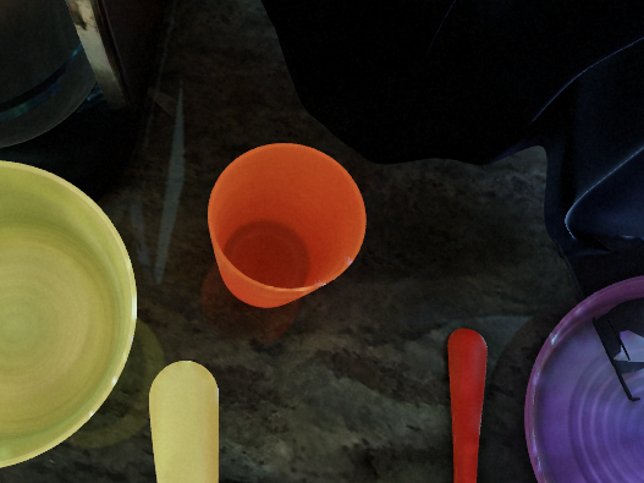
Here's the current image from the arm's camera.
depth of the yellow utensil at [194, 470]
A. 15.9 cm
B. 25.3 cm
A. 15.9 cm
depth of the orange cup at [282, 193]
A. 16.7 cm
B. 32.5 cm
C. 8.6 cm
D. 63.3 cm
B. 32.5 cm
depth of the yellow green bowl at [26, 284]
A. 22.8 cm
B. 43.6 cm
A. 22.8 cm
depth of the surface at [337, 208]
A. 45.3 cm
B. 30.6 cm
B. 30.6 cm
depth of the surface at [629, 154]
A. 36.6 cm
B. 62.3 cm
A. 36.6 cm
depth of the surface at [34, 400]
A. 21.2 cm
B. 12.6 cm
C. 7.5 cm
A. 21.2 cm
